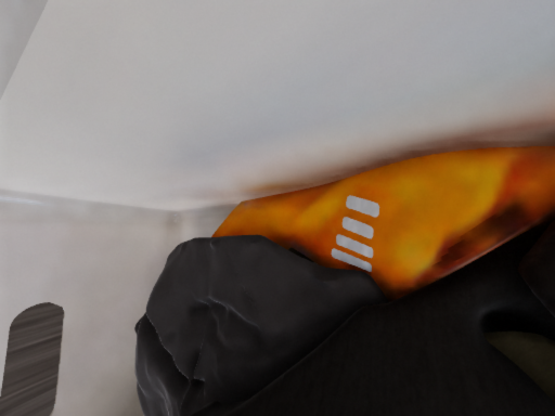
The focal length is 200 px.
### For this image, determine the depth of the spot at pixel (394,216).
69mm.

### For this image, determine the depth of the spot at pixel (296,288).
85mm.

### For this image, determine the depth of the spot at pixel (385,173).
76mm.

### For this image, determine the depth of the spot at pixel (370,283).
76mm.

